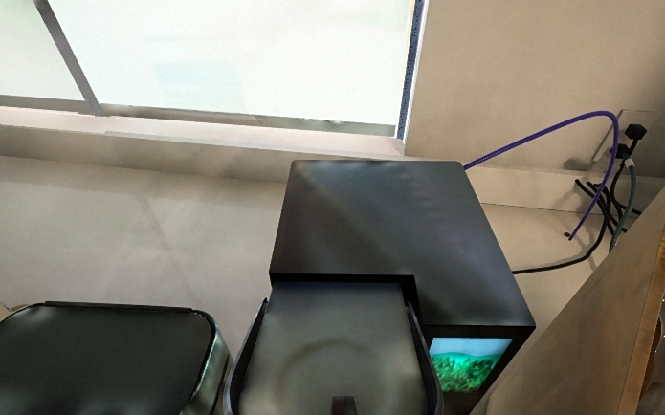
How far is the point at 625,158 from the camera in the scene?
27.95 inches

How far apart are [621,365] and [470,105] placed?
646mm

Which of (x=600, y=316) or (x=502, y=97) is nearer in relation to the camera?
(x=600, y=316)

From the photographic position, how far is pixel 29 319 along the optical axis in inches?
14.13

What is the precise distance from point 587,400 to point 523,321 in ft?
0.213

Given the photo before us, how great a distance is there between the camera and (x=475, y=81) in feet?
2.369

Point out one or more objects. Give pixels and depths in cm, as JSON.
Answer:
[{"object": "dark lidded bin", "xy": [57, 353], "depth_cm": 32.8}]

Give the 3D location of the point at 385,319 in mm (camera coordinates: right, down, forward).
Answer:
(39, 82, 235)

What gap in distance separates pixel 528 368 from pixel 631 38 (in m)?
0.630

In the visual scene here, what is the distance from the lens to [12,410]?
285mm

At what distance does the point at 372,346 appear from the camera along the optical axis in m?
0.212

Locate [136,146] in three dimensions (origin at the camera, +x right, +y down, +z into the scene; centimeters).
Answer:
(-53.0, -15.6, 95.4)

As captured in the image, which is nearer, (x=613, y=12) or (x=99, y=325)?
(x=99, y=325)

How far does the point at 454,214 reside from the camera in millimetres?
330

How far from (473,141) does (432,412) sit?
0.724 meters

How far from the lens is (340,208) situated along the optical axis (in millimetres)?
339

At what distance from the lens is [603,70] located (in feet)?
2.196

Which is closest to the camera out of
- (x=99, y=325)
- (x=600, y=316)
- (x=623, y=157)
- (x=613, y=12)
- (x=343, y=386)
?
(x=343, y=386)
